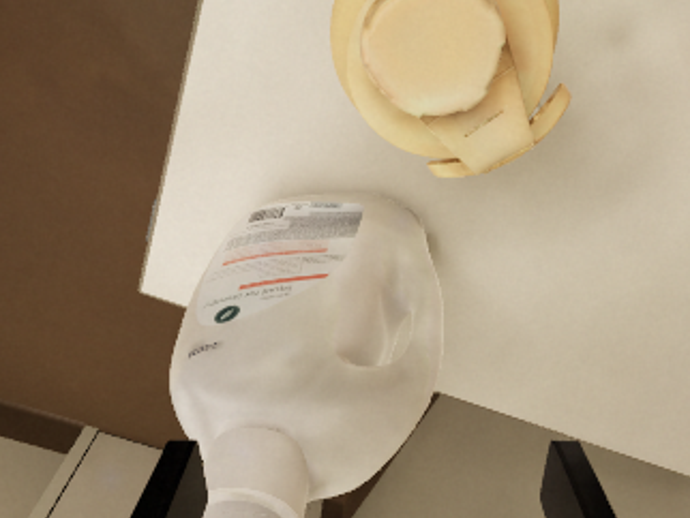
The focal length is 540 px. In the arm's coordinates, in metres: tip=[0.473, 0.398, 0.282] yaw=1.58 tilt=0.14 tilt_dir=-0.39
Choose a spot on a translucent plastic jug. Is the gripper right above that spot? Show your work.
Translucent plastic jug: pixel (309, 287)
Going straight down, the gripper lands at: (394, 92)
Error right in the image ≈ -0.050 m
Error up in the image ≈ -0.087 m
Image right, in the arm's axes = (cos(yaw), sin(yaw)) = (cos(1.58), sin(1.58)) = (-0.009, 1.000)
Image up, in the arm's axes = (-sin(yaw), cos(yaw)) = (-1.000, -0.009)
Move = error right × image right + error up × image up = -0.050 × (-0.009, 1.000) + (-0.087) × (-1.000, -0.009) = (0.087, -0.049) m
New position = tip + move = (0.473, 0.398) + (0.087, -0.049) = (0.560, 0.349) m
Distance to move = √(0.087² + (-0.049)²) = 0.100 m
Lined up (within 0.02 m)? 0.100 ≥ 0.02, so no
